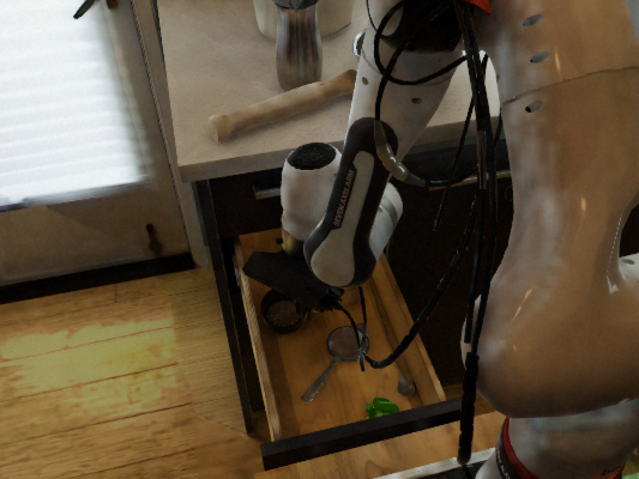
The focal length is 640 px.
Is it pixel column 582, row 31 or the strainer seen at column 343, row 338 that's farther from the camera?
The strainer seen at column 343, row 338
How far from the camera would you say pixel column 61, row 287 is?
~204 centimeters
Let me know whether pixel column 44, row 417 is farther from the camera than 390 centimeters.
No
